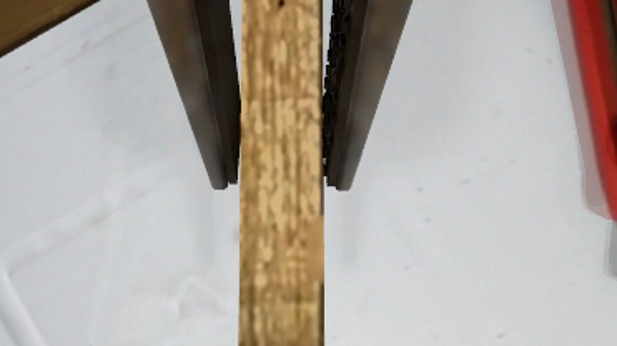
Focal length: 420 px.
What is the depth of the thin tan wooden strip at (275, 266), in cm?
11.0
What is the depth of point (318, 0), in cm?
11.3
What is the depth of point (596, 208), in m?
0.190
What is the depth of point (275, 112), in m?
0.111
